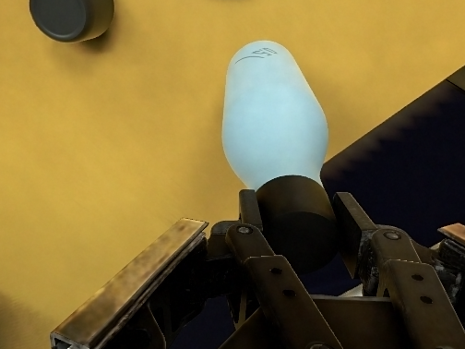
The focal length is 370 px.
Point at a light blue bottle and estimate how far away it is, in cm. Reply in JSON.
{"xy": [287, 124], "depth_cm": 20.2}
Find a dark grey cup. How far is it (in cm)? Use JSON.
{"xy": [76, 18], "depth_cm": 37.7}
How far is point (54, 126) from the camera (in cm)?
51.8
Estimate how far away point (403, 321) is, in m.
0.083
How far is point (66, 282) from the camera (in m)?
0.690
